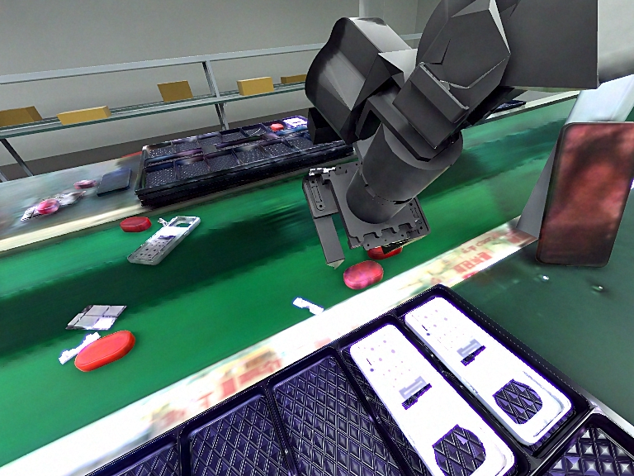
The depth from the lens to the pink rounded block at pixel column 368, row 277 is 34.5 centimetres.
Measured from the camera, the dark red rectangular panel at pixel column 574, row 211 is 32.0 centimetres away.
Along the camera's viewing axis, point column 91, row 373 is 28.2 centimetres out.
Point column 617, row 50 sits 8.3 centimetres from the camera.
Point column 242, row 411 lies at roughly 23.6 centimetres from the camera.
